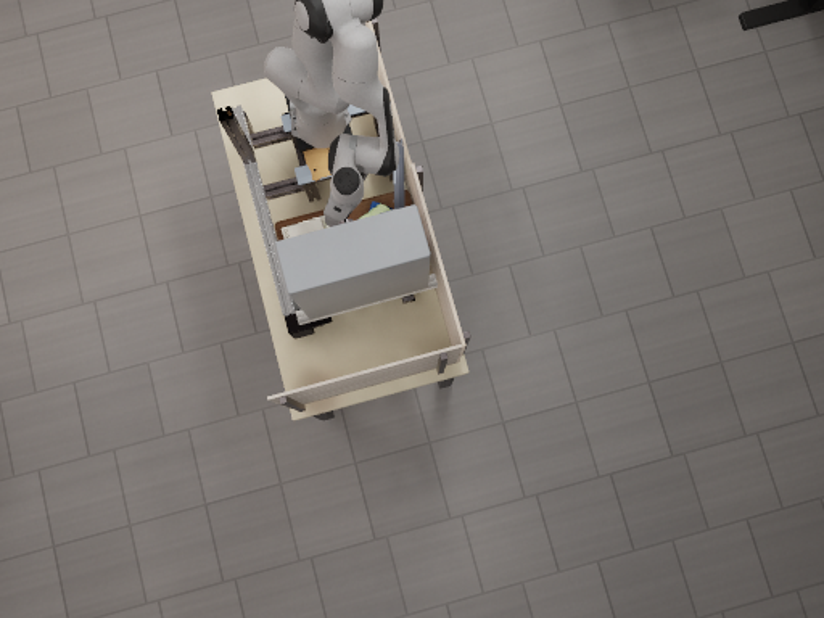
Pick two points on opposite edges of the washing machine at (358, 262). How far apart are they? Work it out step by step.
Real span ≈ 37.6 cm
Edge pixels: (285, 282), (427, 244)
Apparent span = √((427 − 285)² + (282 − 244)²) = 147 px
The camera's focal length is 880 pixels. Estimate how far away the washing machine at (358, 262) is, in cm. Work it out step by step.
Distance = focal length × real span / apparent span = 880 × 37.6 / 147 = 225.1 cm
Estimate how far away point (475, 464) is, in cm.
347.8
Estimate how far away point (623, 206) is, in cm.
365.2
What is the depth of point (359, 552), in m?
3.424
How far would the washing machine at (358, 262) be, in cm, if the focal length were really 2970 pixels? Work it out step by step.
Distance = focal length × real span / apparent span = 2970 × 37.6 / 147 = 759.7 cm
